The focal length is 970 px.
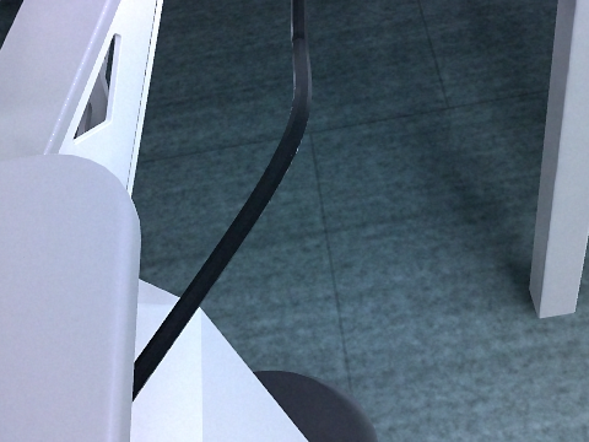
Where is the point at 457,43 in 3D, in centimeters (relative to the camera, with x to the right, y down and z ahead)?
(23.8, -26.0, 141.8)

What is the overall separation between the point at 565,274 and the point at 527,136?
0.960ft

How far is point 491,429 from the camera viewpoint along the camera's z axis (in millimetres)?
1062

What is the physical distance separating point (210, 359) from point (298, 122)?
300mm

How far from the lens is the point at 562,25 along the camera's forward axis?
31.41 inches

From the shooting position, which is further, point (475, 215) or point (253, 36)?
point (253, 36)

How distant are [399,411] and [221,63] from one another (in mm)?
630

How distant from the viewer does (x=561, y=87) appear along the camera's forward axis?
83.7cm

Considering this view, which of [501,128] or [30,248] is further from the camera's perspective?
[501,128]

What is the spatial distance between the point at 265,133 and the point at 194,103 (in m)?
0.13

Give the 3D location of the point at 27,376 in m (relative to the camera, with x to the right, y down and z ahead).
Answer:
(-0.064, 0.037, 0.232)

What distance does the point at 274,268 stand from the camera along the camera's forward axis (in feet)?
4.03

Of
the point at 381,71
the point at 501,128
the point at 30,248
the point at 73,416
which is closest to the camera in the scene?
the point at 73,416

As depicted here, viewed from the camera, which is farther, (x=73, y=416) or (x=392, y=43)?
(x=392, y=43)

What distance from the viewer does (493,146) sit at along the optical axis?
1295 millimetres

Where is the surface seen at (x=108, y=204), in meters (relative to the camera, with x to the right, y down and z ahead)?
(-0.050, -0.004, 0.261)

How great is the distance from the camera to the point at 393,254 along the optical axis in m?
1.22

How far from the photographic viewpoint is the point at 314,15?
1.50 m

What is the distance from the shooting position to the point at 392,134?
4.372 ft

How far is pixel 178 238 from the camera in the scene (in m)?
1.28

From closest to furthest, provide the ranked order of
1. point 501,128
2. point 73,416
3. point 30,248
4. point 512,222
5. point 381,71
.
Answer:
point 73,416 → point 30,248 → point 512,222 → point 501,128 → point 381,71

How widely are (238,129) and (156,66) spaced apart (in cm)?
19.6

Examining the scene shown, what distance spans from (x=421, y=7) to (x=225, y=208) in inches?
17.92
